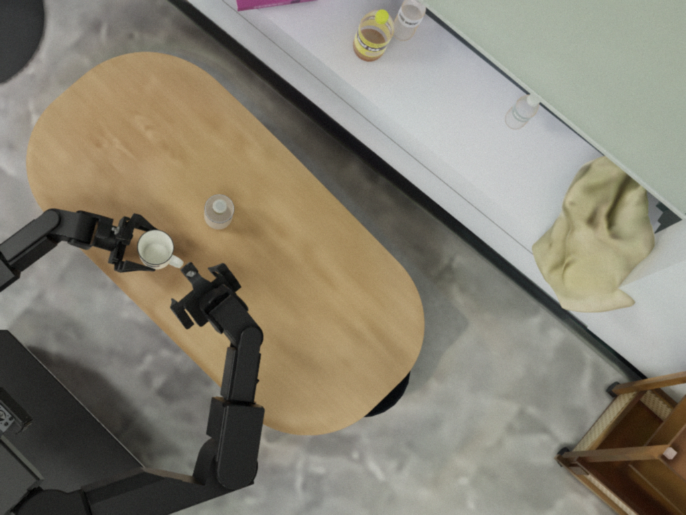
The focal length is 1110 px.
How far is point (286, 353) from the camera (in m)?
2.589
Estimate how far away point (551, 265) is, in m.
2.745
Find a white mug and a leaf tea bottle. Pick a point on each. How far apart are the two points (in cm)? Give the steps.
White mug: at (149, 249), depth ≈ 252.5 cm
Leaf tea bottle: at (364, 45), depth ≈ 273.2 cm
Offset in the image plane ≈ 70.6 cm
Depth offset = 273.2 - 252.5 = 20.7 cm
Distance = √(offset in the image plane² + depth offset²) = √(70.6² + 20.7²) = 73.6 cm
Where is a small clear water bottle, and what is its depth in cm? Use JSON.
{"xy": [516, 115], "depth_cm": 276.1}
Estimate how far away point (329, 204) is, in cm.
267.4
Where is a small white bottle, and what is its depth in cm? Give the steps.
Pixel: (209, 214)
Edge pixels: (204, 211), (233, 211)
Size in the image = 233 - 204 = 29 px
True size ≈ 6.7 cm
Distance from the camera = focal length × true size / size in the image = 1110 × 6.7 / 29 = 256.4 cm
